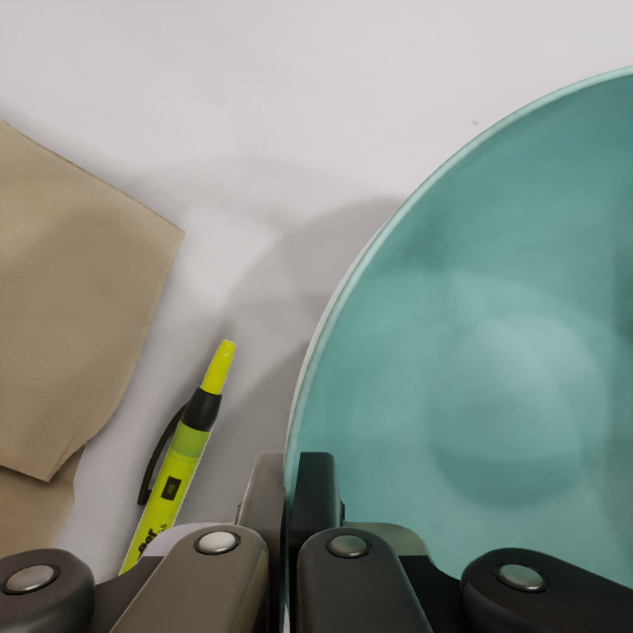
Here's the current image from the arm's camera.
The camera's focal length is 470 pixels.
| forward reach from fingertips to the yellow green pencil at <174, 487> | 7 cm. |
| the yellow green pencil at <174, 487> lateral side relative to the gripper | Left. |
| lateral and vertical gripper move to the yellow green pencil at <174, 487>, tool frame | 5 cm to the left and 3 cm down. |
